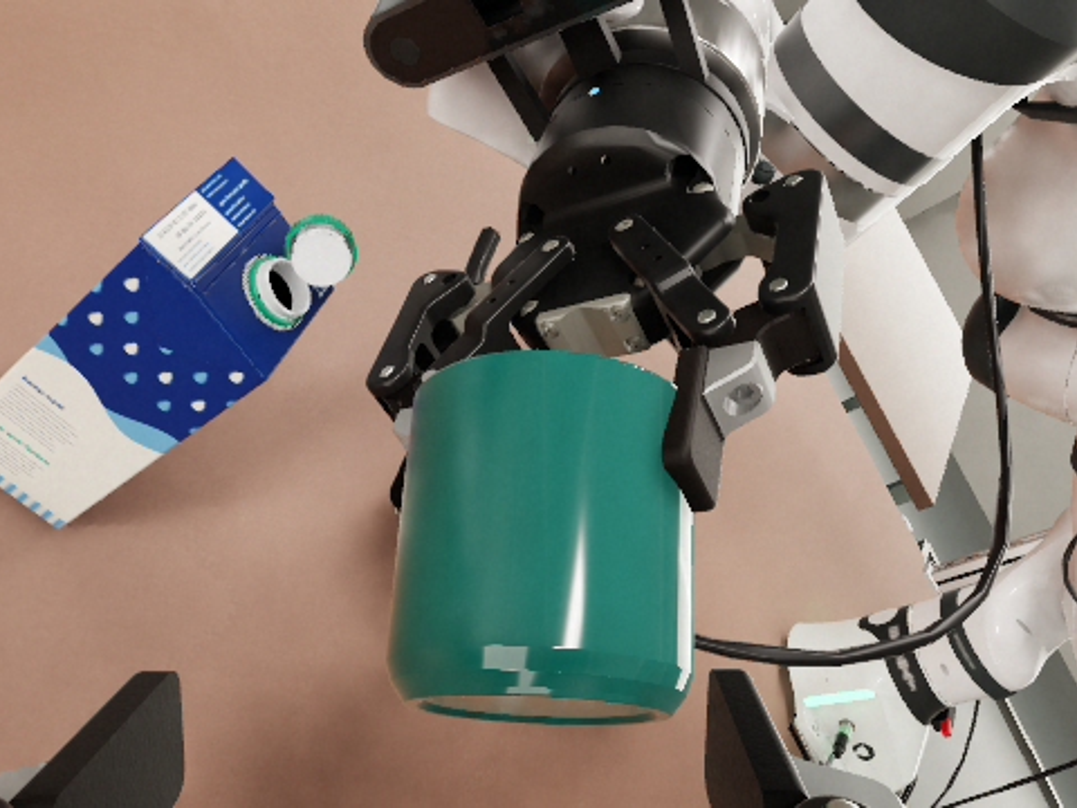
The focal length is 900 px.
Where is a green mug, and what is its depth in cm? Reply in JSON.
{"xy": [537, 559], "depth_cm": 18.1}
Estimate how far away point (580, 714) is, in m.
0.22
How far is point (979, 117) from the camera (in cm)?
37.5
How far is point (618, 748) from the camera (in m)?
0.74
